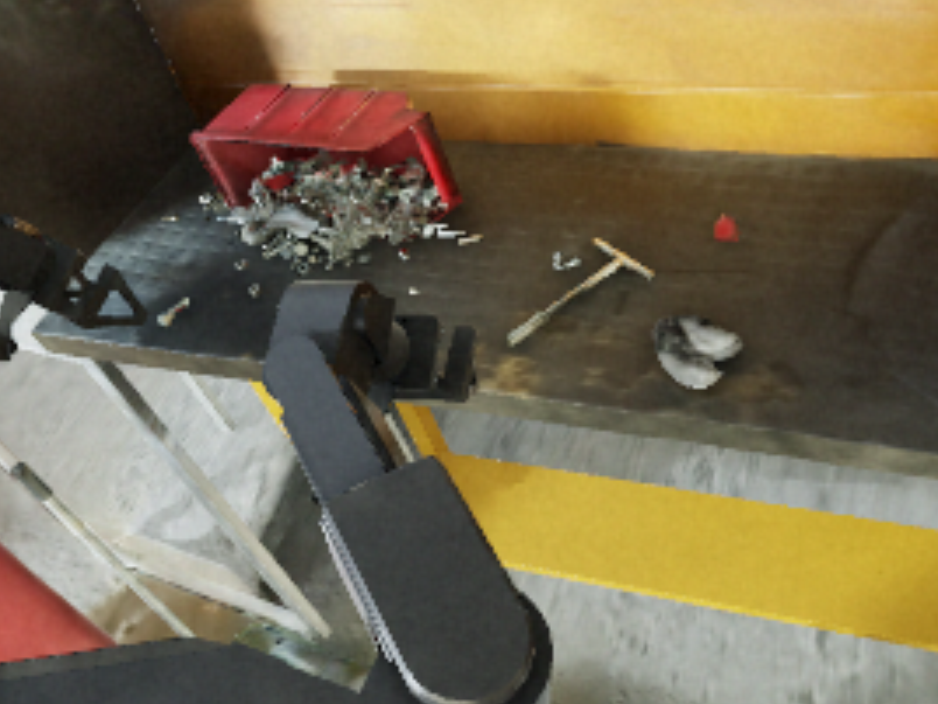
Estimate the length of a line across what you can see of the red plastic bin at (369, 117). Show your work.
Real span: about 32.1 cm
Opposite edges: (193, 140), (447, 158)
Span in the image = sqrt((447 - 193)^2 + (158 - 140)^2) = 255 px
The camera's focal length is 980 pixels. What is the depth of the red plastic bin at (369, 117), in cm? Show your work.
Depth = focal length * real span / span in the image = 980 * 32.1 / 255 = 123.4 cm
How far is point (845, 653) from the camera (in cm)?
184.5
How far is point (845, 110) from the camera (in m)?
1.12
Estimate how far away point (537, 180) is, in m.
1.24
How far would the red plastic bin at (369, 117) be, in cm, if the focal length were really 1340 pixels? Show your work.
Depth = focal length * real span / span in the image = 1340 * 32.1 / 255 = 168.7 cm
